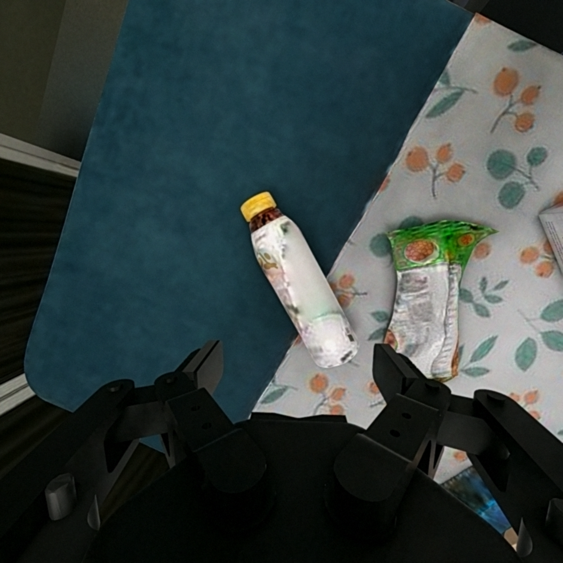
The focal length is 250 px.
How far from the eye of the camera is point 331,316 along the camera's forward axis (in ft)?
0.935

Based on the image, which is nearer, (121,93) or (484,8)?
(121,93)

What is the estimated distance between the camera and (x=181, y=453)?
0.080 metres

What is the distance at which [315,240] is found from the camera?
12.92 inches

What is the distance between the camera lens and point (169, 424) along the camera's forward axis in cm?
8.0

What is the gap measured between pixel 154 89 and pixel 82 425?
1.239 ft

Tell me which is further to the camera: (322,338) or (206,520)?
(322,338)

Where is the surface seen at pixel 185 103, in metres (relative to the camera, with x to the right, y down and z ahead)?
(-0.118, -0.220, 0.310)

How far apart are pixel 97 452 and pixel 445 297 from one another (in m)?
0.343

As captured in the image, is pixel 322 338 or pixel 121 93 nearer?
pixel 322 338

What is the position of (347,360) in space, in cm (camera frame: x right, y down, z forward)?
(7.6, 9.1, 29.0)

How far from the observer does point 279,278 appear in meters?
0.281

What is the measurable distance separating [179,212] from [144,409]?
0.951 ft

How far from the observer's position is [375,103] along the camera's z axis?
11.70 inches

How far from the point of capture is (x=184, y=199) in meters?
0.330

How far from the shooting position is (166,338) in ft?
1.197

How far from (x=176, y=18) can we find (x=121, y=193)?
0.216m
